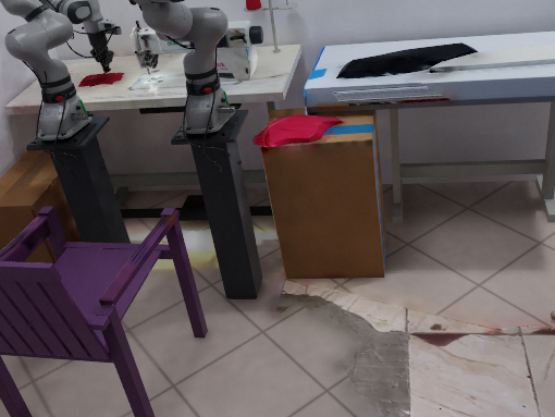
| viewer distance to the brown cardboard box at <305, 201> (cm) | 255 |
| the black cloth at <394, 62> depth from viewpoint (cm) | 259 |
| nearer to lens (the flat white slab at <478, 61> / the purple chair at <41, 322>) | purple chair |
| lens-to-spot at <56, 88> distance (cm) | 236 |
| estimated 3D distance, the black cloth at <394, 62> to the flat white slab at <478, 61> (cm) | 33 |
